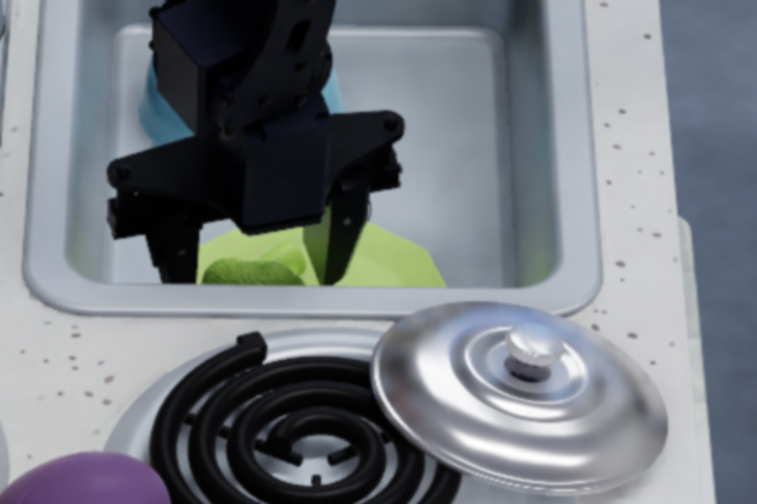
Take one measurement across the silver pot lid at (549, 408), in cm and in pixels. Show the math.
True size ≈ 9.8 cm
Endpoints: (373, 350), (664, 446)
Size in pixels = √((664 − 373)² + (446 − 350)²) = 306 px
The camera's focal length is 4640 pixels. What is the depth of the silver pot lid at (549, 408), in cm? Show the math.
Depth = focal length × true size ÷ size in pixels = 4640 × 9.8 ÷ 306 = 148.6 cm
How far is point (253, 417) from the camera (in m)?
1.476
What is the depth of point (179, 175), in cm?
154.6
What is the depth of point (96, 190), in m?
1.647
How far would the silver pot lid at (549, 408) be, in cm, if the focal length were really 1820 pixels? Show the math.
Depth = focal length × true size ÷ size in pixels = 1820 × 9.8 ÷ 306 = 58.3 cm
